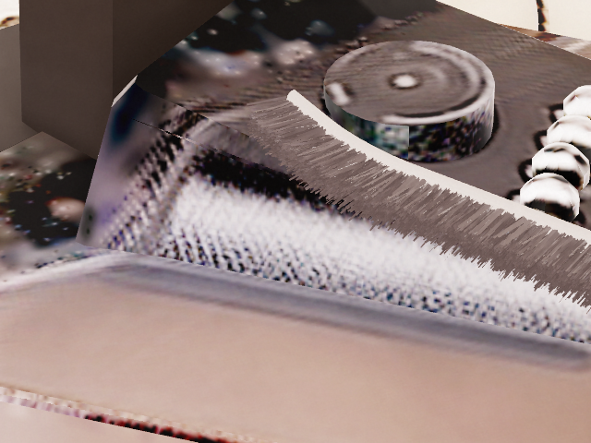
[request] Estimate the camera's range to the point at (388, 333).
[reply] 71.7 cm.
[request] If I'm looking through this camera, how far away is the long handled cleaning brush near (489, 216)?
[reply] 60.6 cm.
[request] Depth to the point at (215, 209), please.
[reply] 74.0 cm.
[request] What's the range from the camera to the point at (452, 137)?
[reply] 73.7 cm.
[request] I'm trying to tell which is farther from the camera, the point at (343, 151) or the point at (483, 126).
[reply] The point at (483, 126).
